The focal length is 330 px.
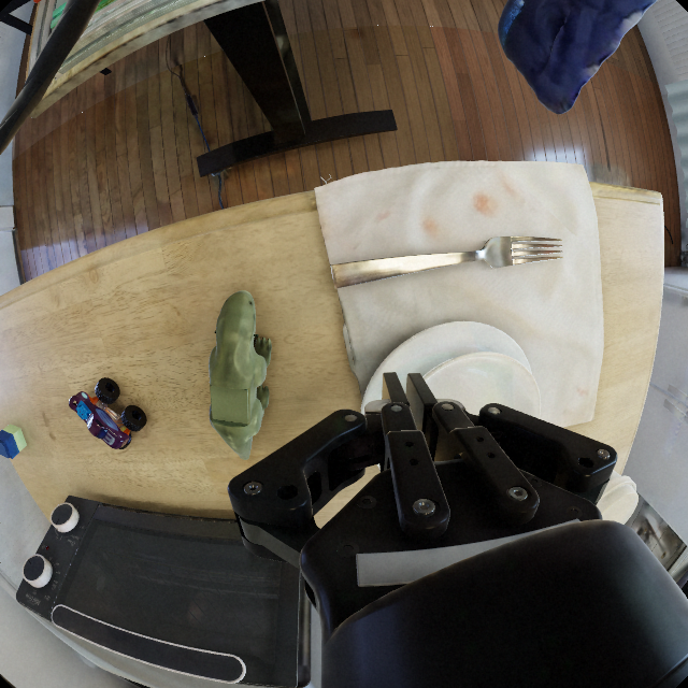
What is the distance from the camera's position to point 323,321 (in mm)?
275

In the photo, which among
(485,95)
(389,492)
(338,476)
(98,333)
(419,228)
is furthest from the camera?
(485,95)

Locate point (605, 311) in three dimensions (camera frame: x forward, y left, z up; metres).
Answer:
(0.279, -0.285, 0.036)

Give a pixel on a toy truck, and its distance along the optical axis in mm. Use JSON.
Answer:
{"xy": [109, 430], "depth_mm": 257}

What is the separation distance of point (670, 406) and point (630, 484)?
1147 mm

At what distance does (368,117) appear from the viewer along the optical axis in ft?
2.87

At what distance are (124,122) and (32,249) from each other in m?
0.78

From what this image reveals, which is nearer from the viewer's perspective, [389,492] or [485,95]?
[389,492]

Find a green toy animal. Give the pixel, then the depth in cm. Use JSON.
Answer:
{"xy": [239, 370], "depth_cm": 22.9}

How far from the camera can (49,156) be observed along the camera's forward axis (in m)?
0.91

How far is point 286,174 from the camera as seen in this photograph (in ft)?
3.40

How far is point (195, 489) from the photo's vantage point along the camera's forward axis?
333 millimetres

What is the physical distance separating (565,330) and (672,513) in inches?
55.72

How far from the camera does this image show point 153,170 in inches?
39.23

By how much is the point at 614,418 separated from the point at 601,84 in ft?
5.47

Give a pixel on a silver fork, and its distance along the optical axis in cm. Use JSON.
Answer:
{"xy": [371, 268], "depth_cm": 25.5}

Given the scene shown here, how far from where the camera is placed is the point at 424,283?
0.26 m

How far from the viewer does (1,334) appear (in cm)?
26.4

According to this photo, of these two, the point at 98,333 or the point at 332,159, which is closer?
the point at 98,333

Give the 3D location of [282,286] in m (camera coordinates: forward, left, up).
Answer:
(0.265, 0.051, 0.047)
